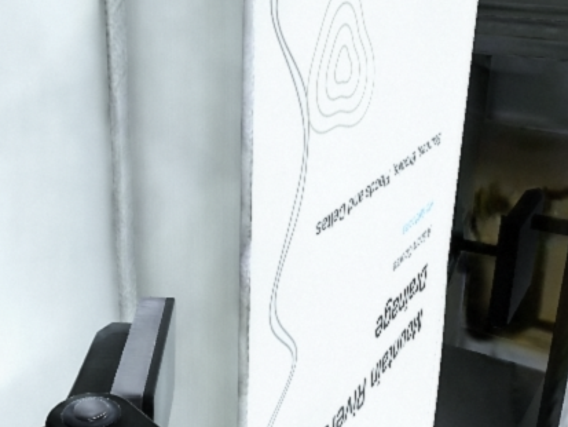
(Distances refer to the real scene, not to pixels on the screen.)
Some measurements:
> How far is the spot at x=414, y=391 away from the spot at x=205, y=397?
6.5 inches
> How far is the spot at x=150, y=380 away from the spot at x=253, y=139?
2.8 inches
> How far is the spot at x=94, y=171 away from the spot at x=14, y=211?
1.0 inches
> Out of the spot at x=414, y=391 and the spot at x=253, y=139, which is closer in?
The spot at x=253, y=139
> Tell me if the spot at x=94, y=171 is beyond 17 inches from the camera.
Nope
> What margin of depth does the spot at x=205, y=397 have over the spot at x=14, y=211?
1.7 inches
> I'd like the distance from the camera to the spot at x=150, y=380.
4.6 inches
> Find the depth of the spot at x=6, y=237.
6.5 inches
